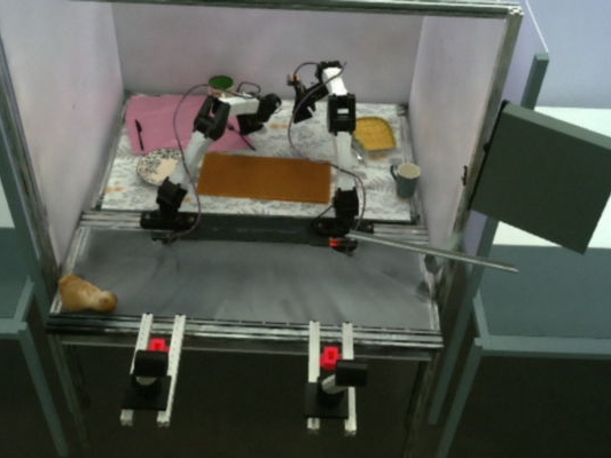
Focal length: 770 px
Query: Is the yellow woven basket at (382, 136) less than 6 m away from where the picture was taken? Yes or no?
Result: Yes
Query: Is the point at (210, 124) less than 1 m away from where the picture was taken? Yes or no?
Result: No
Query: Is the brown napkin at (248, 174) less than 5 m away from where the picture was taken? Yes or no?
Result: Yes
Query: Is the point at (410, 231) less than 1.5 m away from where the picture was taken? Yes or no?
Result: No
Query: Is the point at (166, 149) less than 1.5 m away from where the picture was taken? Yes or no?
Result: No
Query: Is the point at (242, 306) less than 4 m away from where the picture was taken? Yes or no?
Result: Yes
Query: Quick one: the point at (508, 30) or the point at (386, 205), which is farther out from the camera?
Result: point at (386, 205)
